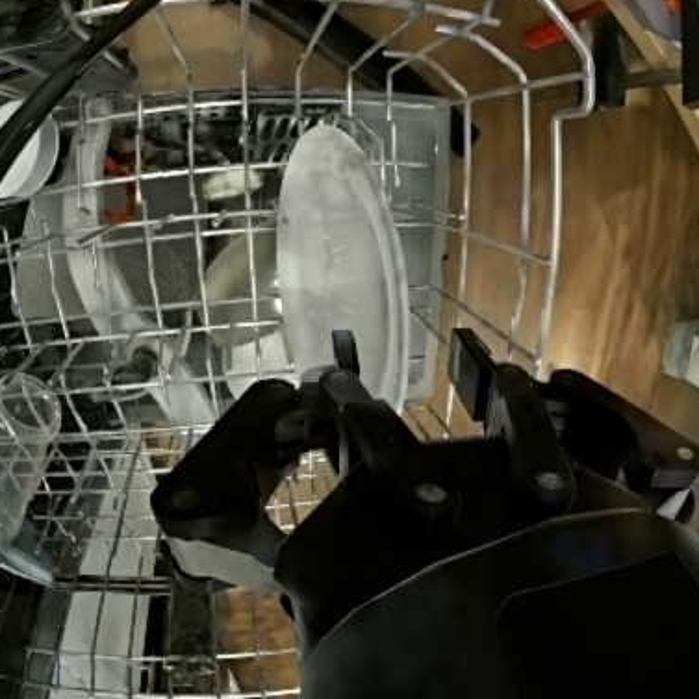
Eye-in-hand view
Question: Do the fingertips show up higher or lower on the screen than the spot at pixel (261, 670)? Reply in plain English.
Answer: The fingertips are higher in the image.

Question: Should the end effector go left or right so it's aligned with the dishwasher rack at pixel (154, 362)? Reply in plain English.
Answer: From the hand's current position, the dishwasher rack at pixel (154, 362) is to the left.

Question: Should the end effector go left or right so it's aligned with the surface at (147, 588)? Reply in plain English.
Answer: From the hand's current position, the surface at (147, 588) is to the left.

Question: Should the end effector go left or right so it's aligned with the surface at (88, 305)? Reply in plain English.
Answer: From the hand's current position, the surface at (88, 305) is to the left.

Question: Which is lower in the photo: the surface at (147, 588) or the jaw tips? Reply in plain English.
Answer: In the photo, the surface at (147, 588) appears lower than the jaw tips.

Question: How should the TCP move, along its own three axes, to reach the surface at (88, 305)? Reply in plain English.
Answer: The TCP reaches the surface at (88, 305) after a tool-frame translation of 0.241 m left, 0.031 m down and 0.173 m forward.

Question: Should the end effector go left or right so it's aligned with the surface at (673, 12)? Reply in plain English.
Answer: From the hand's current position, the surface at (673, 12) is to the right.

